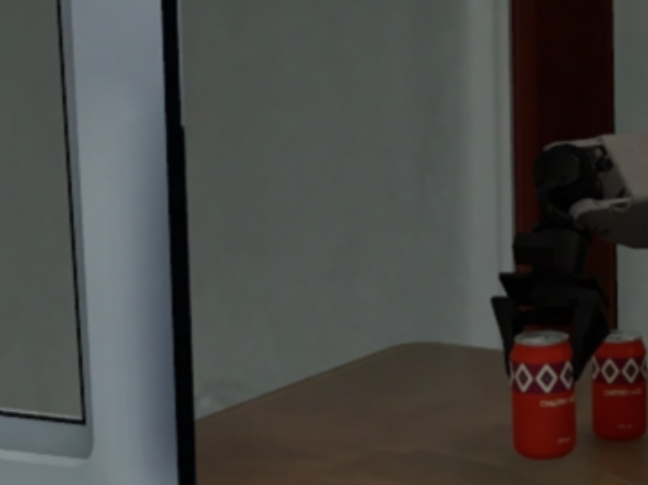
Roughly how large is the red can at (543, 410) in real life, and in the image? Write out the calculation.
Physical span ≈ 13.2 cm
Edges: (543, 331), (543, 459)
Span in the image = 459 - 331 = 128 px
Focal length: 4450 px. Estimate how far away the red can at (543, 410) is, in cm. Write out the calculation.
Distance from the camera = focal length × physical span / span in the image = 4450 × 13.2 / 128 = 458.9 cm
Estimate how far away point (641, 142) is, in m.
4.62
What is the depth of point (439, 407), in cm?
533.9
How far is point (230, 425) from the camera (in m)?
5.26
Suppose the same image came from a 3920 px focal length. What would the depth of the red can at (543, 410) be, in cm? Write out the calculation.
Distance from the camera = focal length × physical span / span in the image = 3920 × 13.2 / 128 = 404.2 cm
